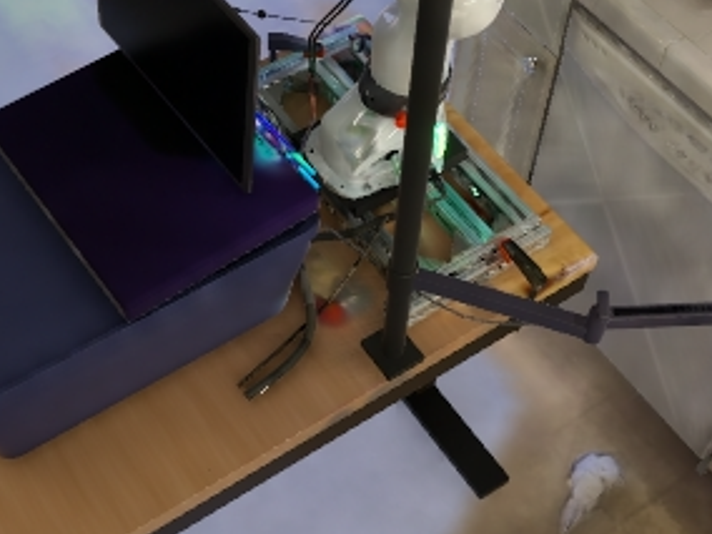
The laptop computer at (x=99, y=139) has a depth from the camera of one hundred forty-four centimetres.
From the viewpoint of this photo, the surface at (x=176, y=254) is one hundred thirty-four centimetres away.
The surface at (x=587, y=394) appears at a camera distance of two hundred forty-five centimetres.
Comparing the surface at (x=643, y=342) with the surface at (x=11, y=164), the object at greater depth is the surface at (x=643, y=342).
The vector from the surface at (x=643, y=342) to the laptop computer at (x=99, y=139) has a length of one hundred twenty-three centimetres.
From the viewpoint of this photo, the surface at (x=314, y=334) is one hundred fifty-six centimetres away.
